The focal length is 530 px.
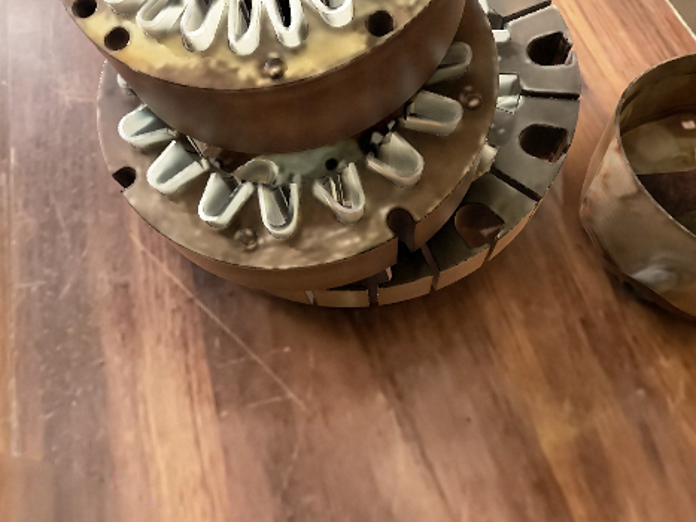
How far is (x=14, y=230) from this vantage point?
165 millimetres

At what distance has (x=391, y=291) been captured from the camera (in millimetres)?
149

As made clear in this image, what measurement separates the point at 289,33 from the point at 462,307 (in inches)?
4.23

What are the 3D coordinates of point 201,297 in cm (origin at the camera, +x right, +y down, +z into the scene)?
(-4.6, 1.2, 16.4)

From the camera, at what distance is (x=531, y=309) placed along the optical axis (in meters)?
0.180

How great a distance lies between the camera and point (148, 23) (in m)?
0.103

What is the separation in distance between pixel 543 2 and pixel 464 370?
0.385 feet

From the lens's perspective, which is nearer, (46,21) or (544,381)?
(544,381)

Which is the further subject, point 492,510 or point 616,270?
point 616,270

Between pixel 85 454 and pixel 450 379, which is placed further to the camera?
pixel 450 379

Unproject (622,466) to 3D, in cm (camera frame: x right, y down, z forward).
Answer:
(8.1, 6.1, 15.9)

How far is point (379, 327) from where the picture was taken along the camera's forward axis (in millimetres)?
169

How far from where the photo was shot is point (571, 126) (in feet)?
0.515

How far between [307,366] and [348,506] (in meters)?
0.041

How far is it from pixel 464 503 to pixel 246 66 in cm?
12.5

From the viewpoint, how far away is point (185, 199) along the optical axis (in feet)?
0.425

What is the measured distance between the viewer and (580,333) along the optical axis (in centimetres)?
17.9

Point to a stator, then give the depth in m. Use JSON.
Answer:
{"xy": [309, 246], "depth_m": 0.123}
